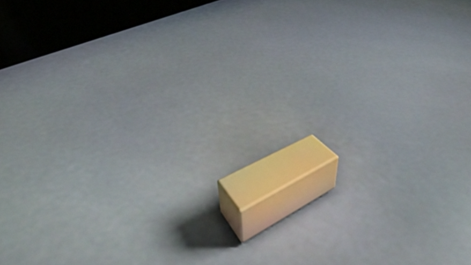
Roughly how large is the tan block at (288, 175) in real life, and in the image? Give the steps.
Physical span ≈ 6.1 cm
Opposite edges: (223, 215), (331, 150)
Span in pixels = √((331 - 223)² + (215 - 150)²) = 126 px
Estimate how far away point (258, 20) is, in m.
0.399
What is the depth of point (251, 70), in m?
0.326
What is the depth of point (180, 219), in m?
0.211
